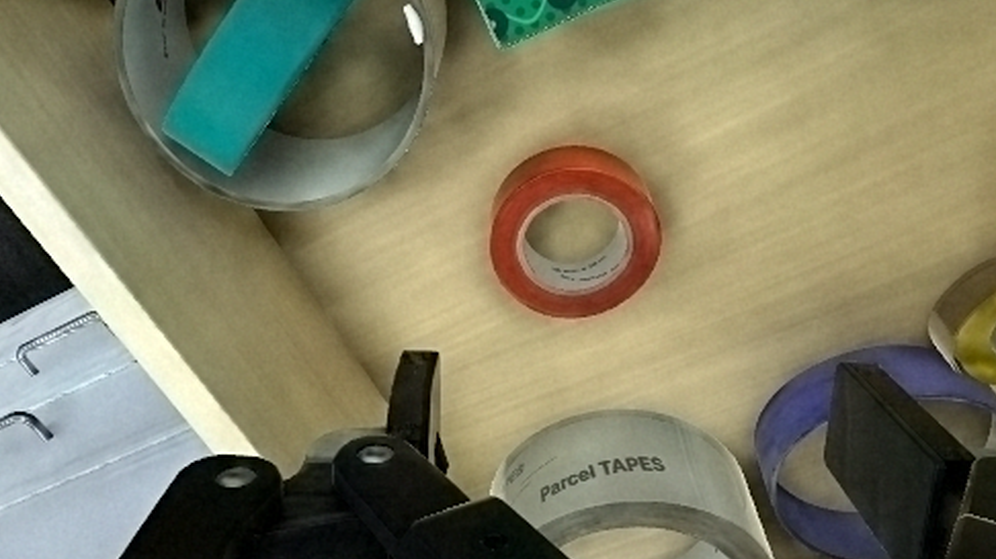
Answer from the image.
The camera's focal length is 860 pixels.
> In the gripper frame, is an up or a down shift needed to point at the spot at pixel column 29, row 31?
up
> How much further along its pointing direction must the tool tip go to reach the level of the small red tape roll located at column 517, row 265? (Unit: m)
0.103
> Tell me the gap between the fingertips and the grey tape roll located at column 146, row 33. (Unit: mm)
156
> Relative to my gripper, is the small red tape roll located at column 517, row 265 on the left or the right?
left
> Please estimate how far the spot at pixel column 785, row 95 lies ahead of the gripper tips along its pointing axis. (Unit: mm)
111
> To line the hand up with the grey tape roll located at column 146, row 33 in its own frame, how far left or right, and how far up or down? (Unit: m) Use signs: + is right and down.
(-0.120, -0.065)
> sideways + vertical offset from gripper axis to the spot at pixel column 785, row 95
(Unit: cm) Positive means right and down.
(6.2, -4.5)
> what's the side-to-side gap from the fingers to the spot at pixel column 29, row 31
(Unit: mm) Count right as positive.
-144
